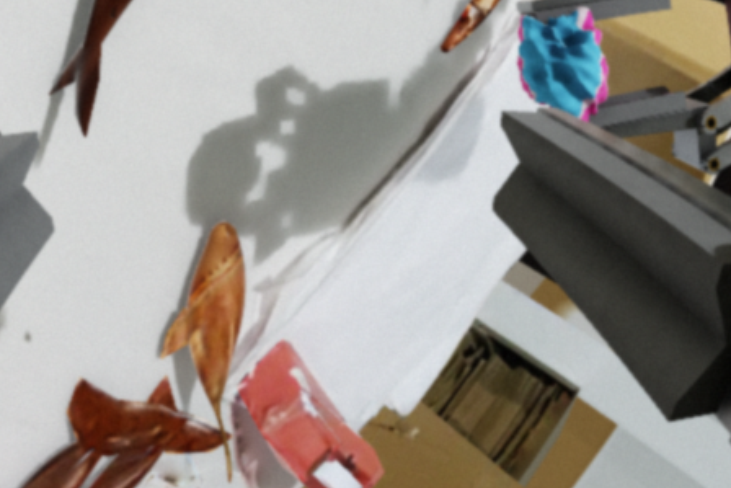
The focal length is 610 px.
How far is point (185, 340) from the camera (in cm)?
42.3
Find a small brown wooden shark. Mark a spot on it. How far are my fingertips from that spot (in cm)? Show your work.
Where the fingertips would meet: at (270, 142), depth: about 11.8 cm
Small brown wooden shark: at (225, 278), depth: about 39.5 cm
Ahead = object depth - fingertip depth = 39.5 - 11.8 = 27.7 cm
Right of the fingertips: about -3.9 cm
Down from the fingertips: about 2.4 cm
Straight-line distance = sqrt(ahead^2 + right^2 + down^2) = sqrt(27.7^2 + (-3.9)^2 + 2.4^2) = 28.1 cm
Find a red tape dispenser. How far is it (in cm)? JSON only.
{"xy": [270, 390], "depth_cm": 52.1}
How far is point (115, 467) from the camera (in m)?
0.441
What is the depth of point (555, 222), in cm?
8.9
